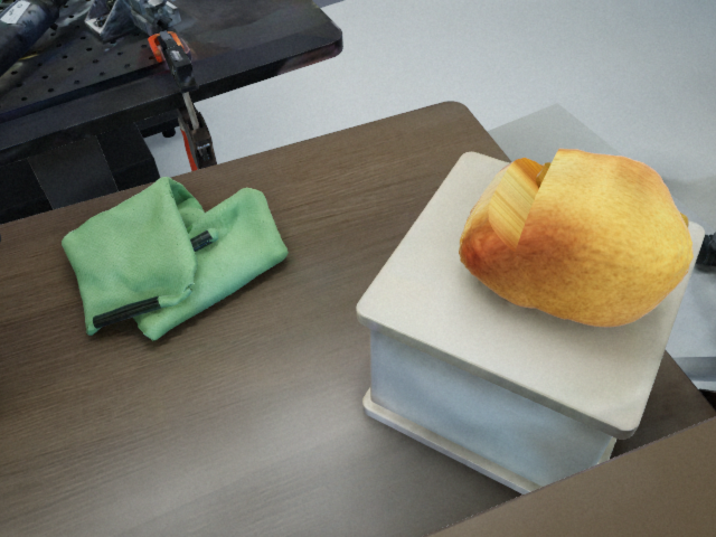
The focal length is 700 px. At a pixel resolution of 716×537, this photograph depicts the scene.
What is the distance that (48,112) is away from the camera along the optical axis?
659mm

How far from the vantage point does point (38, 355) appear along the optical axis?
48.8cm

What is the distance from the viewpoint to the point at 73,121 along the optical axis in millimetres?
648

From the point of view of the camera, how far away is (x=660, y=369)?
0.471 meters

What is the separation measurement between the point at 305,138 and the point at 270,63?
104.8cm

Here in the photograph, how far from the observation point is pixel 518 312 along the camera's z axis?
366 millimetres

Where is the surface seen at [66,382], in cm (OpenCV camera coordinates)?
(-20.0, 7.8, 47.4)

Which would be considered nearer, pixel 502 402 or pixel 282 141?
pixel 502 402

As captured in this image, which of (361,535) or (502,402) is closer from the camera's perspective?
(502,402)

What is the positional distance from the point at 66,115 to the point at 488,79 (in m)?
1.417

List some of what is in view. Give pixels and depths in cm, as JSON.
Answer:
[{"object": "green cloth", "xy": [163, 273], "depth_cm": 49.5}]

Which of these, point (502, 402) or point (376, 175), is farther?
point (376, 175)

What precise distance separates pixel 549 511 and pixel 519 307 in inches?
4.60

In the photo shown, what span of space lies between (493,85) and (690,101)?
0.493 meters

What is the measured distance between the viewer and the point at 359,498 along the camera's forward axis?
0.418 metres

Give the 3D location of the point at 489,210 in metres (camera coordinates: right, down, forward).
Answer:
(0.064, -0.028, 0.341)

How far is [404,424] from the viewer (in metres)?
0.438

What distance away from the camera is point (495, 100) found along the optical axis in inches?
71.47
